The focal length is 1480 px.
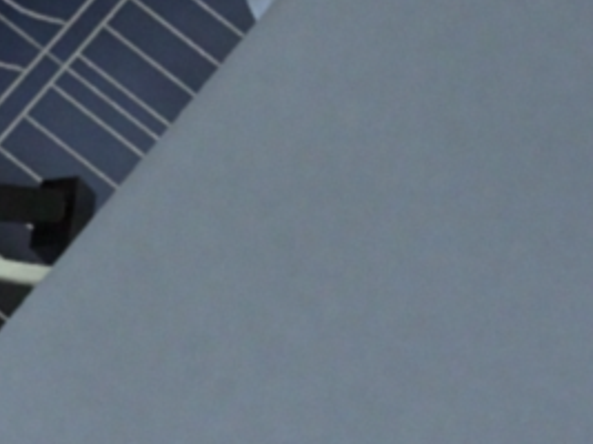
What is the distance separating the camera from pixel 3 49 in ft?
3.414

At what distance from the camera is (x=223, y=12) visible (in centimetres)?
109.2

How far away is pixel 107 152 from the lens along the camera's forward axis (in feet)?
3.403

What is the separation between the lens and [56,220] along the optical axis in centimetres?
78.8

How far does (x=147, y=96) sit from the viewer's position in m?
1.057

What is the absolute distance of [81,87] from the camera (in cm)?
104.7
